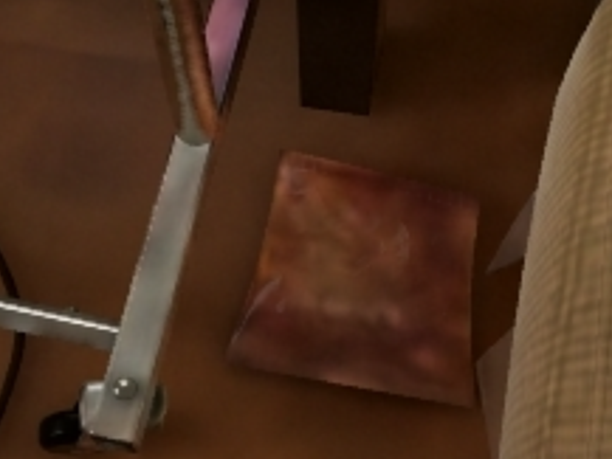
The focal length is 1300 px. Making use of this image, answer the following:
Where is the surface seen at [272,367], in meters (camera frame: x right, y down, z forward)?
(-0.020, 0.084, 0.799)

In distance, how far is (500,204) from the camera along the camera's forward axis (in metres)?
0.848

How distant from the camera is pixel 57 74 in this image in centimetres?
88.2

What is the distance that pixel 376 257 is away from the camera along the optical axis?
78.8 centimetres

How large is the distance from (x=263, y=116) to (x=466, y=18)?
0.159 metres

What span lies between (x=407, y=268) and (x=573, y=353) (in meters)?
0.433

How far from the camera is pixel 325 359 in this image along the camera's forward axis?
796 mm

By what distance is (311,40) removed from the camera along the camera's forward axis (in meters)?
0.779

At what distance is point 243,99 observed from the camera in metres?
0.875

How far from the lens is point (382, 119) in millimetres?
869

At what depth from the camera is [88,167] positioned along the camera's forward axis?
860 millimetres

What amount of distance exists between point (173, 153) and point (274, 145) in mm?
152

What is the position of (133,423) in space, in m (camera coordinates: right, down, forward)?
(-0.088, 0.100, 0.673)

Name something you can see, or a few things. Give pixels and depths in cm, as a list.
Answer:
- reddish square (382, 311): 78.5 cm

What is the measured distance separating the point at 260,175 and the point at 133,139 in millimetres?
88
